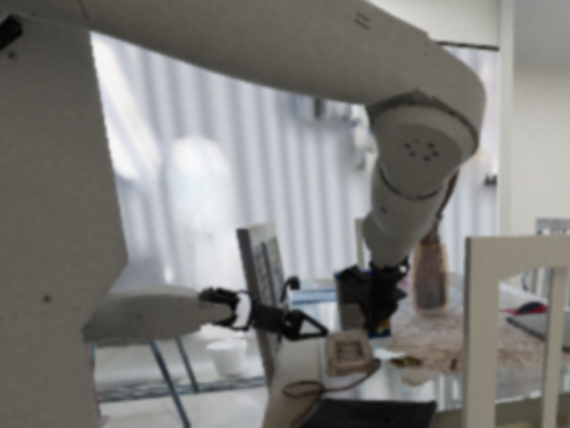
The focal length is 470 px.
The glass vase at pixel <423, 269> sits 1.47 m from the camera.
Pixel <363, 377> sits 0.92 m from the camera.
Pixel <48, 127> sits 0.67 m from the camera.
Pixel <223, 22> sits 0.45 m from the camera.
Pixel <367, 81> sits 0.45 m from the camera.
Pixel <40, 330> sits 0.65 m from the camera.
